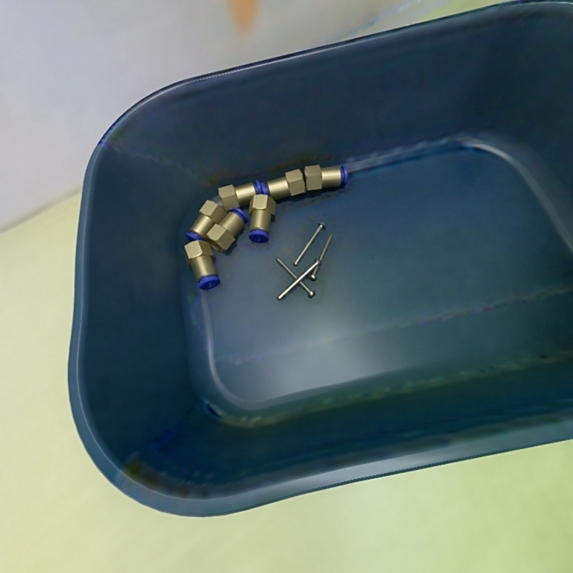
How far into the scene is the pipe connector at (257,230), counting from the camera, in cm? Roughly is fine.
16 cm
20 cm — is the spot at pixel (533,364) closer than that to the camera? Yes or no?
Yes
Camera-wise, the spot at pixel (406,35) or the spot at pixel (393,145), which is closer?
The spot at pixel (406,35)
